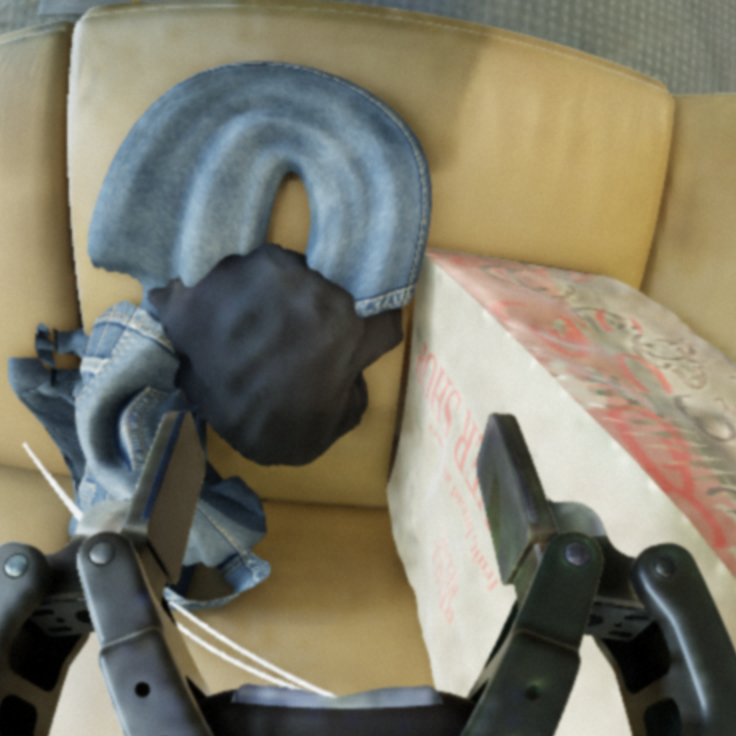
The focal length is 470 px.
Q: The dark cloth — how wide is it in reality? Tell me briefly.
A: Close to 21.4 cm.
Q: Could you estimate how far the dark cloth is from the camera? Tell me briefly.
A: About 33.4 cm.
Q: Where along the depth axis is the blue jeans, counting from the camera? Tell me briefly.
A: Roughly 32.6 cm.
